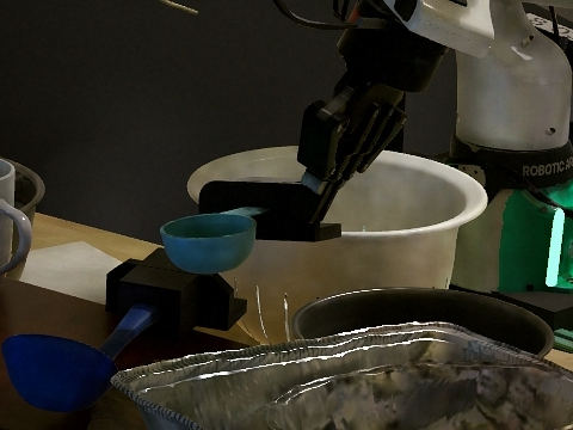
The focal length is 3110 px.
Tell me which of the point at (401, 311) and the blue ladle at pixel (42, 378) sits nearer to the lens.
=> the blue ladle at pixel (42, 378)
Checking: how far is the point at (201, 288) from my camera right now, in m?
=> The point at (201, 288) sits about 2.38 metres away.
Which is closer: the point at (541, 94), the point at (5, 186)?
=> The point at (5, 186) is nearer the lens.
